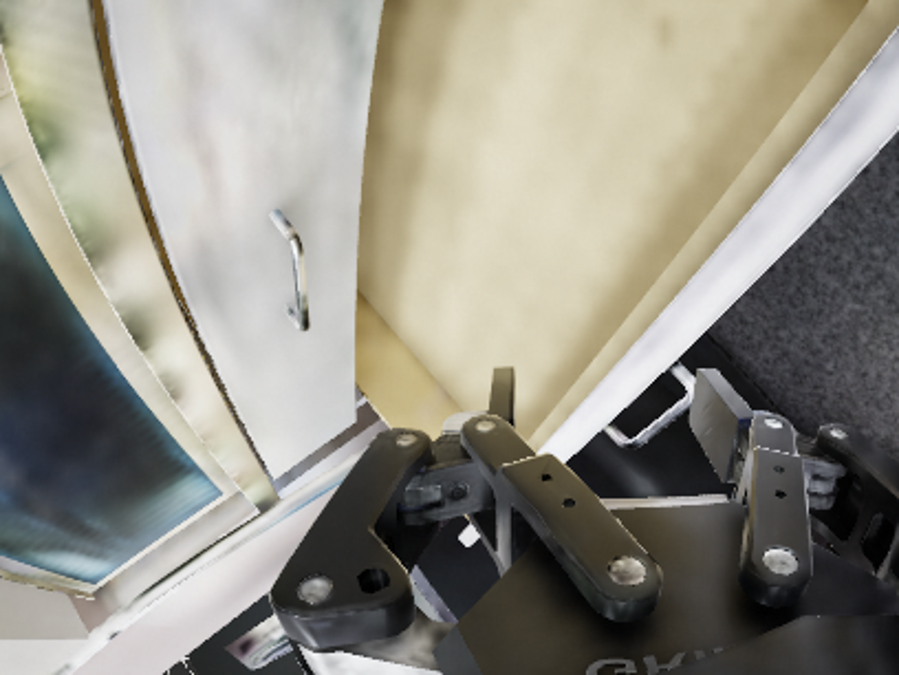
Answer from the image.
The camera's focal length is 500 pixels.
What's the depth of pixel (x=7, y=323) in this frame? Use a full sentence.
The distance from the camera to pixel (x=7, y=323) comes out to 20.2 cm.
side-to-side offset of pixel (x=7, y=323) from fingertips
Use a full sentence.
Seen from the wrist camera, pixel (x=7, y=323) is offset from the fingertips by 36.4 cm to the left.
What's the image-vertical offset of pixel (x=406, y=14) from the gripper's line in the wrist camera? Use a full sentence.
According to the wrist camera, pixel (x=406, y=14) sits relative to the claw's center line at 21.8 cm up.
How far is pixel (x=342, y=248) from the end of the gripper fingers? Use a full sentence.
From the end effector fingertips to pixel (x=342, y=248) it is 28.0 cm.
You're trying to reach pixel (x=406, y=14). Move left or right? Use a full sentence.
From the hand's current position, pixel (x=406, y=14) is to the left.
how far in front of the tool tip is pixel (x=406, y=14), along the approach
Use a full sentence.
Along the tool axis, pixel (x=406, y=14) sits beyond the tool tip by 30.4 cm.
